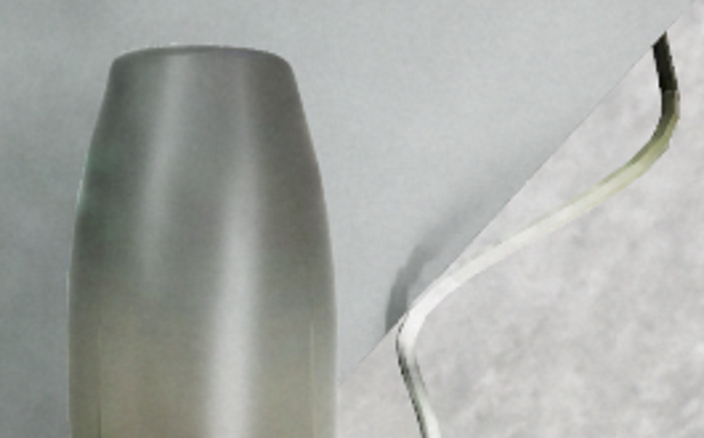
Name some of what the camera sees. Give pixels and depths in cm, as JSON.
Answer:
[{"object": "dark cylinder", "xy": [203, 378], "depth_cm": 10.5}]

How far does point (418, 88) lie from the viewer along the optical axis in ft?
0.72

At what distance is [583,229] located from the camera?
1.14m

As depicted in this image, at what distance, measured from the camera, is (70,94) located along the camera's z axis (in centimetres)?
20.7

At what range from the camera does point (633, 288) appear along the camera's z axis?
3.765 feet

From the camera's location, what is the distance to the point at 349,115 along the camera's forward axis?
217 millimetres

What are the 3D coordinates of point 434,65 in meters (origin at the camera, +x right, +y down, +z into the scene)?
(0.020, -0.037, 0.220)

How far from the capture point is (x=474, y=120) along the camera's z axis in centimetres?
22.2

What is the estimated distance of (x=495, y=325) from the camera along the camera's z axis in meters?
1.12

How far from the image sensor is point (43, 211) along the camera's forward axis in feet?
0.68
